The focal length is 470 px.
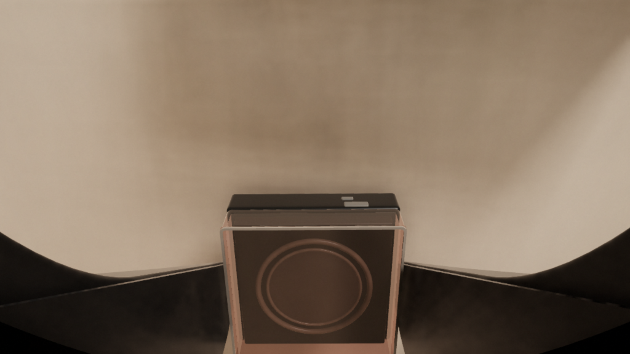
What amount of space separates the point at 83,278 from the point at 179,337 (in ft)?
0.112

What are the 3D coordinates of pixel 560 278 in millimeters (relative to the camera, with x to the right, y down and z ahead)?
(25, 10, 47)

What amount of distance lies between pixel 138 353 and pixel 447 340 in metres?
0.050

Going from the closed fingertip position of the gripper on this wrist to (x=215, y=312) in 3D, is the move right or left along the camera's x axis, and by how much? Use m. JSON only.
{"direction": "left", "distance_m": 0.021}

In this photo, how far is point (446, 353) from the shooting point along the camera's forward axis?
0.081 metres

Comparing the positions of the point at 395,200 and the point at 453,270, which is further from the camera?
the point at 395,200

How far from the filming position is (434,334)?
88 millimetres

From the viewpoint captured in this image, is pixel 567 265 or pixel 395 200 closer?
pixel 567 265

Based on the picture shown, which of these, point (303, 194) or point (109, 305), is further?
point (303, 194)

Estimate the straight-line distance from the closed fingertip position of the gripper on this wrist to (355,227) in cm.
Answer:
2.7

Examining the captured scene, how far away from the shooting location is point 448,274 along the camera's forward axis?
0.079m

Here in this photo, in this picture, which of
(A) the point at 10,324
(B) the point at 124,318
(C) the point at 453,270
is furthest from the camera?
(C) the point at 453,270

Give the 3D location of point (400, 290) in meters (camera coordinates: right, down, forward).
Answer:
(0.021, 0.027, 0.112)

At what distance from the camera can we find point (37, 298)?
4.3 cm

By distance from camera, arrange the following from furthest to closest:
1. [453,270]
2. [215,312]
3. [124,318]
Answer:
[215,312] > [453,270] > [124,318]

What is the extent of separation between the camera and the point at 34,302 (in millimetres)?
41

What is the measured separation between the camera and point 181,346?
0.267 feet

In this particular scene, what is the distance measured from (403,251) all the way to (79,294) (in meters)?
0.075

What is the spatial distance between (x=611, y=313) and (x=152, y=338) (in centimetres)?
5.8

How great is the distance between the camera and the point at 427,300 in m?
0.092

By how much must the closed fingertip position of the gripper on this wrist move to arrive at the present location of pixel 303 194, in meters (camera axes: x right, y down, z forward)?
(-0.002, -0.022, -0.005)

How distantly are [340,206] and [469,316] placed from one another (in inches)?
1.94

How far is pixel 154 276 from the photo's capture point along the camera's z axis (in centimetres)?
7.1

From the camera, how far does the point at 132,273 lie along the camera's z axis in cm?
7.1

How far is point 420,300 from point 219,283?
4.5 cm

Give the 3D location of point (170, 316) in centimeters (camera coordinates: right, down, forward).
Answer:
(-2.3, 2.3, 7.6)
